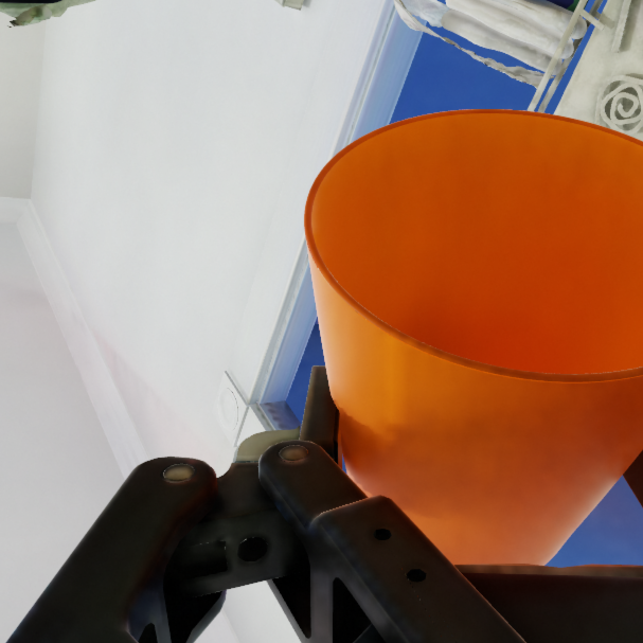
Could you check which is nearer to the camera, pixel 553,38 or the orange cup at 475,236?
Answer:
The orange cup at 475,236 is nearer.
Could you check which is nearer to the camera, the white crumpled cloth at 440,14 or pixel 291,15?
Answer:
The white crumpled cloth at 440,14 is nearer.
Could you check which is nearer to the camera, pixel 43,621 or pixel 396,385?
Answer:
Pixel 43,621 is nearer.
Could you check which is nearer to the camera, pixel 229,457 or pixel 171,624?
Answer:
Pixel 171,624 is nearer.
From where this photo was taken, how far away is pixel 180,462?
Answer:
I'd say 11.7 centimeters.
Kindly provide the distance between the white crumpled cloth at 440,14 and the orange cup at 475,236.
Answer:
Just about 59.1 centimeters.
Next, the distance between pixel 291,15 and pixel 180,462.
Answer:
About 142.2 centimeters, straight-line.
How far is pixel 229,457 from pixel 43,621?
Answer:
166.5 centimeters
